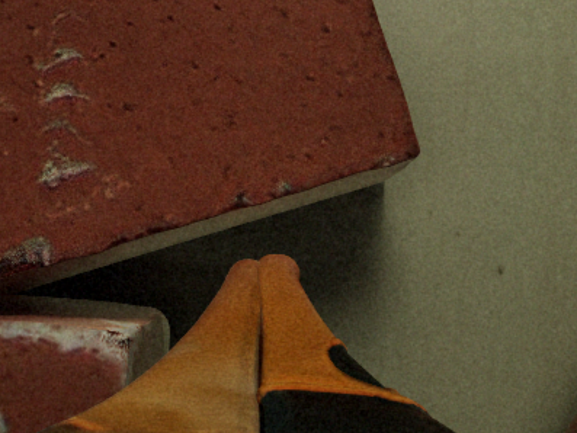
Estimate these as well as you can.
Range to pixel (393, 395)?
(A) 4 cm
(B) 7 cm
B
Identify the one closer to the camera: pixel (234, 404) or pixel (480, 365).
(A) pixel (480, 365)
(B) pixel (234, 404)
B
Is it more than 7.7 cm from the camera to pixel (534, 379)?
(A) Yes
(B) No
A
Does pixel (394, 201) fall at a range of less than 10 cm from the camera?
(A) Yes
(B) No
B
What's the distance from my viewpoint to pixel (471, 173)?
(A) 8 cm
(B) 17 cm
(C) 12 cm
B
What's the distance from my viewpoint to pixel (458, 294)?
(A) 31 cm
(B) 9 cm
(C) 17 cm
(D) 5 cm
C
